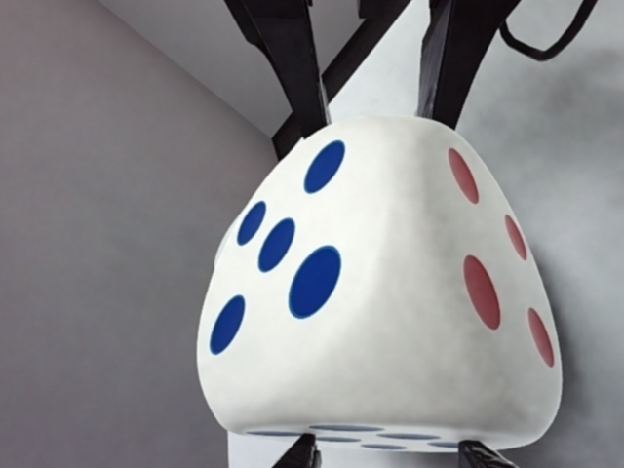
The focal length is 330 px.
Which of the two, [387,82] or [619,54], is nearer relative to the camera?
[619,54]

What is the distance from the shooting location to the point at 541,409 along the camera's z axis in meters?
0.058

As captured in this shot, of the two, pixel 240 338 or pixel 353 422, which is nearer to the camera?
pixel 353 422

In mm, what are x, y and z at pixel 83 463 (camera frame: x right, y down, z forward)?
(-291, 303, 464)

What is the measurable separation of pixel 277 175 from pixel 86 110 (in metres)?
1.368

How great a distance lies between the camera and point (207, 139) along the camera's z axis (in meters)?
1.843

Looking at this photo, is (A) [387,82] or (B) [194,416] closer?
(A) [387,82]

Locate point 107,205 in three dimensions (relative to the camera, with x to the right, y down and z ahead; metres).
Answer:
(-0.489, -0.065, 0.916)

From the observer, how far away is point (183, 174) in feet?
4.410

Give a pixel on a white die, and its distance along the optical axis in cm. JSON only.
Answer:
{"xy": [432, 353], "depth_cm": 4.9}

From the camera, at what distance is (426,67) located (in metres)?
0.133

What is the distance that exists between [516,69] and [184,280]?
83.7 centimetres

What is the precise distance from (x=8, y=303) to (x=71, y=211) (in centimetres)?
29.5

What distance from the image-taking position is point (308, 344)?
0.184 ft

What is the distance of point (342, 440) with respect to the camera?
9.3 cm

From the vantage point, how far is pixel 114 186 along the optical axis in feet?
3.268

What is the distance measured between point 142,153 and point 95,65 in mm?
618

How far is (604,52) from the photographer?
0.477ft
